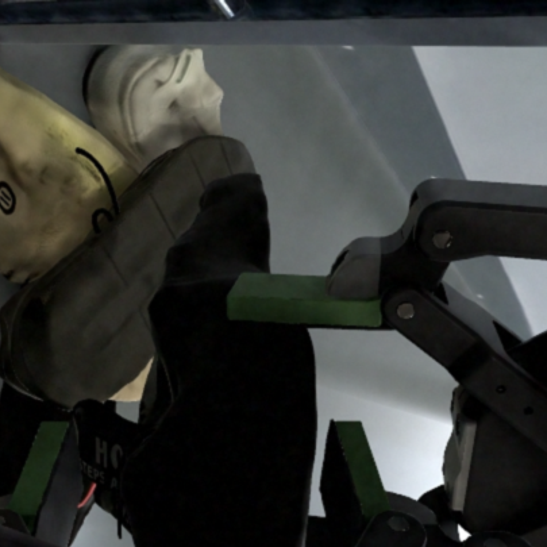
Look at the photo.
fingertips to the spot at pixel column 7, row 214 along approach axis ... 23.5 centimetres.
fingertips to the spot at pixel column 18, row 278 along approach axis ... 23.4 centimetres.
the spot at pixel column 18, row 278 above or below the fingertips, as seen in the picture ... Above.
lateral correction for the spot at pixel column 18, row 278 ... Left.
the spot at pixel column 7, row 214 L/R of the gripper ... Left.
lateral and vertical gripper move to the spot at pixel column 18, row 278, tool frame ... Left by 12.1 centimetres, then down by 3.7 centimetres.
